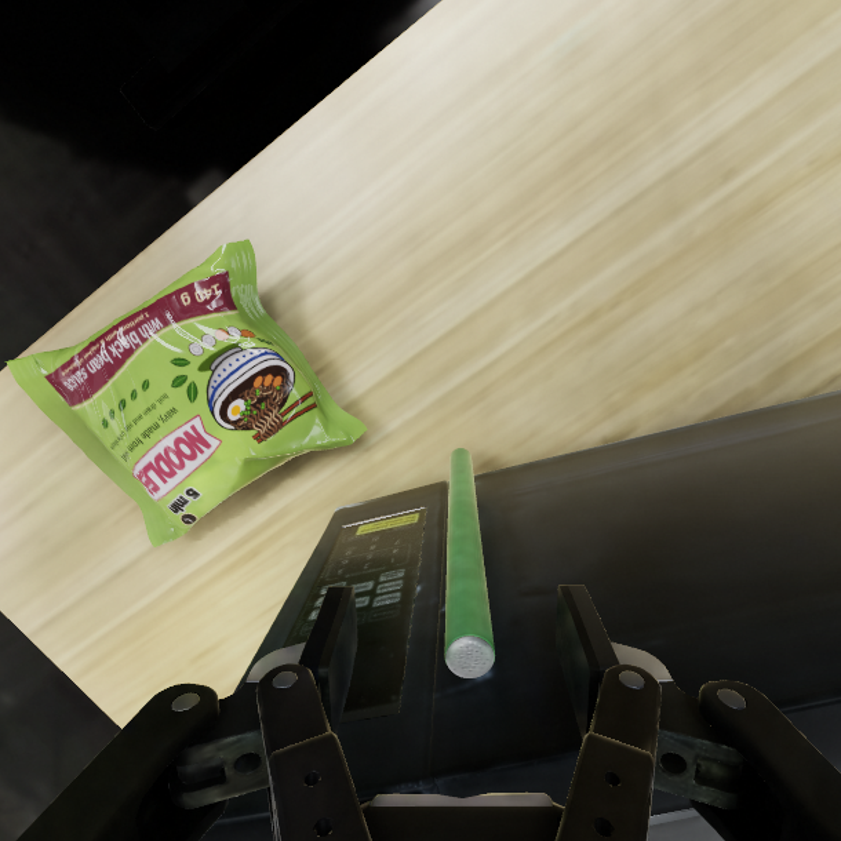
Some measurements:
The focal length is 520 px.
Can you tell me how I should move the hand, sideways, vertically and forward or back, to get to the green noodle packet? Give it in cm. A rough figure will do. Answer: Left: 16 cm; up: 3 cm; forward: 17 cm
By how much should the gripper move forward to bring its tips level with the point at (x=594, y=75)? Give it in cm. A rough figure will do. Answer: 23 cm
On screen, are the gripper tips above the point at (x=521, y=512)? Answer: No
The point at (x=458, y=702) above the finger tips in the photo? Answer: No
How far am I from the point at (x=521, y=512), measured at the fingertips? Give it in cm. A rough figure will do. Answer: 14 cm
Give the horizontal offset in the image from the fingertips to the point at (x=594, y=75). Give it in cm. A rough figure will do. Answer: Right: 9 cm
